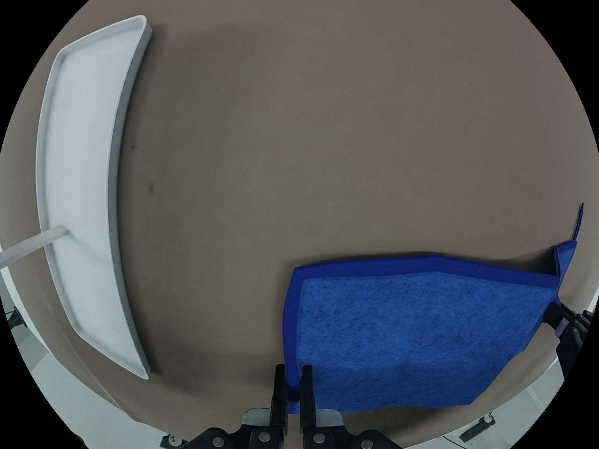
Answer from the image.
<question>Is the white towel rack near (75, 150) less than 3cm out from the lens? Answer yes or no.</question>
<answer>No</answer>
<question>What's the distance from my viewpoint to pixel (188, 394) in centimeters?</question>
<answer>13.0cm</answer>
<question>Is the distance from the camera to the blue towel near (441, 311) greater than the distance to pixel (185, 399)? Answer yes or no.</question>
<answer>No</answer>
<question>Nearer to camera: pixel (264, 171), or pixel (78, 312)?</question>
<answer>Pixel (264, 171)</answer>
